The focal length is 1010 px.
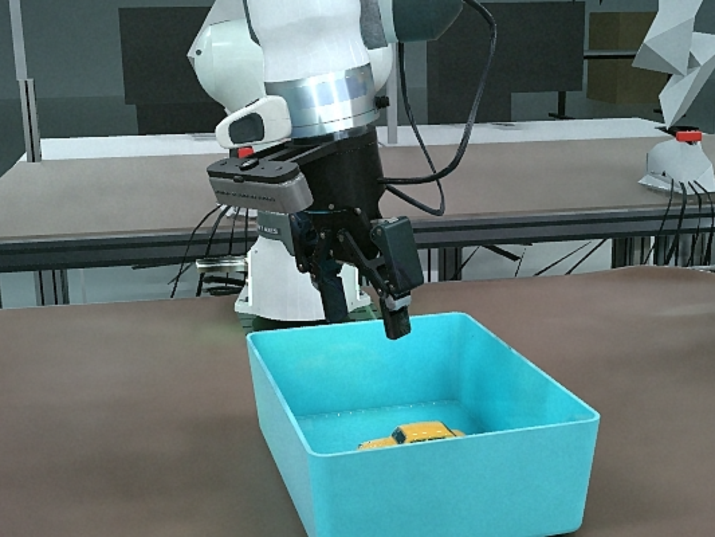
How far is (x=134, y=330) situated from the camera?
1.402 m

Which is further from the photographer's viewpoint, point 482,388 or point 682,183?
point 682,183

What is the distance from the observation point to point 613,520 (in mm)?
854

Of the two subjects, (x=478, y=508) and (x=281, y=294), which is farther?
(x=281, y=294)

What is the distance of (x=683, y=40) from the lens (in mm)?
2396

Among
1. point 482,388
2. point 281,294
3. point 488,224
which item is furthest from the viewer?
point 488,224

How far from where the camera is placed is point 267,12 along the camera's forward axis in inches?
30.40

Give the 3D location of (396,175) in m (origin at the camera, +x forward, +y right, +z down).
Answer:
(2.801, 0.108, -0.258)

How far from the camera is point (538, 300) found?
1512 millimetres

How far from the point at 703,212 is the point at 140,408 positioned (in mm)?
1600

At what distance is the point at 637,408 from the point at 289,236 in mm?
492

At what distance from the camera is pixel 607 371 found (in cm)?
120.8

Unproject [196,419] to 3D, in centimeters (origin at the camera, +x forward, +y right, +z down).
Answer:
(108.9, -17.3, 16.2)

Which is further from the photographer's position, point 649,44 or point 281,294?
point 649,44

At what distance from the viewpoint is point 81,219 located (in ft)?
7.421

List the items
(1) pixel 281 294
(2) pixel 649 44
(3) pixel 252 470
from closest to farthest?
(3) pixel 252 470 → (1) pixel 281 294 → (2) pixel 649 44

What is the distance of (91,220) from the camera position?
2.245 meters

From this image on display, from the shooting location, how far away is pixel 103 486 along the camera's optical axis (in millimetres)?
937

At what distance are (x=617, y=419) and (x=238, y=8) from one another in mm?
1482

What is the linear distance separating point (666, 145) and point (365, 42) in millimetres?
1750

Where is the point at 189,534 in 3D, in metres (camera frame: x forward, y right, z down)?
(0.846, -0.140, 0.222)

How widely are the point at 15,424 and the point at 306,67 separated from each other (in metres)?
0.551

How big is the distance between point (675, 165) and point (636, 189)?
0.123 metres
